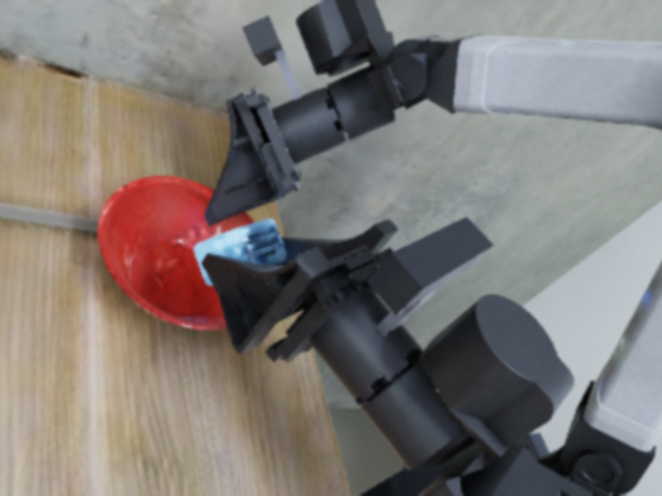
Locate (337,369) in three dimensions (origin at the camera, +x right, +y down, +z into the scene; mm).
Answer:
(4, 79, 378)

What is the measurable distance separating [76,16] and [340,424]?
1319 millimetres

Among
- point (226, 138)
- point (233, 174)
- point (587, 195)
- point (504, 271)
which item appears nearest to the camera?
point (233, 174)

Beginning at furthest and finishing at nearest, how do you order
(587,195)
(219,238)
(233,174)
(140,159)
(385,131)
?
(587,195) → (385,131) → (140,159) → (233,174) → (219,238)

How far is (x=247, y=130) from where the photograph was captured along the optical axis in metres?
0.525

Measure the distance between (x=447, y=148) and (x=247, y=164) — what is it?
0.454 metres

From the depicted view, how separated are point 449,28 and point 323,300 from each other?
0.517 m

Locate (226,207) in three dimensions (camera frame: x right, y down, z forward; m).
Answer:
(-0.101, -0.039, 0.559)

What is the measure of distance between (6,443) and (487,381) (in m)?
0.312

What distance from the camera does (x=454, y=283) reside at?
1.260 meters

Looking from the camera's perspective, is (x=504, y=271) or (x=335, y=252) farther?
(x=504, y=271)

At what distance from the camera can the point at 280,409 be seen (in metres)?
0.512

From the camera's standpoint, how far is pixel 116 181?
57.2 centimetres

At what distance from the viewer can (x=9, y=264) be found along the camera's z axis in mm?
457

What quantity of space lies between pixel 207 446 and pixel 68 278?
0.182 m

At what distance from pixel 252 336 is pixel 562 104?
0.933 feet

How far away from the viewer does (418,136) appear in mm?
875

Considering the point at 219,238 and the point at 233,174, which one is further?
the point at 233,174

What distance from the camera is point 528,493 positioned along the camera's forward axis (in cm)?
34.6

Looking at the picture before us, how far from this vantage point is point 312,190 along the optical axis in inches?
35.80

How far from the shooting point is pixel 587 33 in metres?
0.800

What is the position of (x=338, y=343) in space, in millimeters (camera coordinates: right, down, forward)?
(5, 61, 371)
